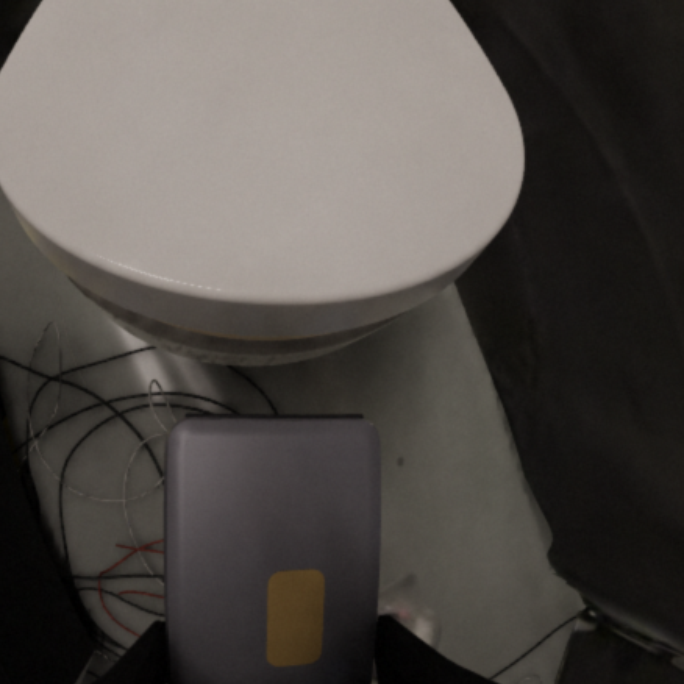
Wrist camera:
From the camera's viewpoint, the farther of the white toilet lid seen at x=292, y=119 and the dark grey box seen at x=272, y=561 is the white toilet lid.
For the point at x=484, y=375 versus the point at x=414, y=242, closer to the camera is the point at x=414, y=242.
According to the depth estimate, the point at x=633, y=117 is 354 mm from the camera.
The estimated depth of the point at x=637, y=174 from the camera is 382 mm.
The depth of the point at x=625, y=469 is 464 mm.
